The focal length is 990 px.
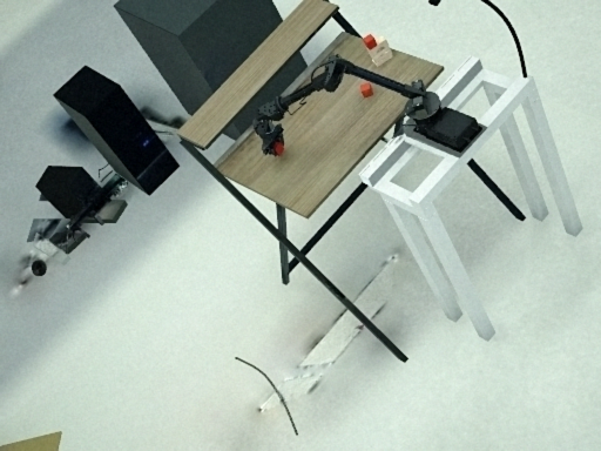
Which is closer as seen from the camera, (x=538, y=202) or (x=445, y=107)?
(x=445, y=107)

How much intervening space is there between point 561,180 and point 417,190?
0.633 m

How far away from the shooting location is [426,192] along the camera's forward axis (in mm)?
2701

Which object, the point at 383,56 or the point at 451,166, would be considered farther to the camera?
the point at 383,56

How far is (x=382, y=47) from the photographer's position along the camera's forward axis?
10.079ft

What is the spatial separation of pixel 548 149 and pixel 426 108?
1.562 ft

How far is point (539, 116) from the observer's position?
290.2 centimetres

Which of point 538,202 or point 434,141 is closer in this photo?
point 434,141

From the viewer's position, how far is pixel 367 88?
300.4 cm

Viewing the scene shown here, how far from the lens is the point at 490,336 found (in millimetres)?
3176

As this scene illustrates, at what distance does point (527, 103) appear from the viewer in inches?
112.73

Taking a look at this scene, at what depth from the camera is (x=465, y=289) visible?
298.7 centimetres

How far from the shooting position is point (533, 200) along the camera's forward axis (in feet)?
10.858

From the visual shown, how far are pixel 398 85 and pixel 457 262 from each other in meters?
0.556

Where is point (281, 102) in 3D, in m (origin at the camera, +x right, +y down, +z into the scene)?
(-0.055, -0.345, 2.800)

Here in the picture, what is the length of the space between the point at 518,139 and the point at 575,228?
1.275 feet

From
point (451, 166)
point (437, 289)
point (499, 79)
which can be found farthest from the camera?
point (437, 289)

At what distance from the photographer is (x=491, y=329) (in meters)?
3.165

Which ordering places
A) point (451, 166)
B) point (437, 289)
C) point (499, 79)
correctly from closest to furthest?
point (451, 166), point (499, 79), point (437, 289)

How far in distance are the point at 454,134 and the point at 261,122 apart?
0.552m

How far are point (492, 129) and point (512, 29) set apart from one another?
27.9 cm

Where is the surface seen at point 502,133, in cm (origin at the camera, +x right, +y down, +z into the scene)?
(63.2, -28.8, 310.6)

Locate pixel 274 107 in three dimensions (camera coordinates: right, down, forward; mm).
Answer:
(-75, -333, 2805)
